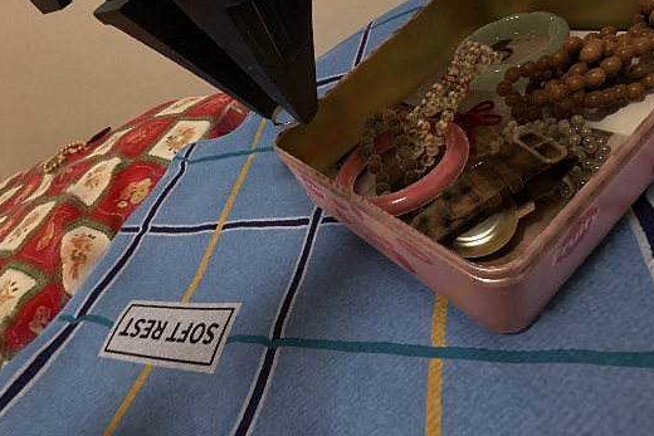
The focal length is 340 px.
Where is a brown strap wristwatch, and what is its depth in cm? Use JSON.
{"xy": [476, 200], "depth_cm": 13.6}
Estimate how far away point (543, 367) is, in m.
0.119
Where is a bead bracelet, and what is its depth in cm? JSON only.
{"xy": [396, 127], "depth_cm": 19.1}
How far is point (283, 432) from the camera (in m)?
0.141
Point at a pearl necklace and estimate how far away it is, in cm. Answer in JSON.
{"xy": [450, 83], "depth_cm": 20.1}
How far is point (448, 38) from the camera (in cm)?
24.2
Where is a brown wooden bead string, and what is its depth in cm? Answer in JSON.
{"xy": [600, 79], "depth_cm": 15.5}
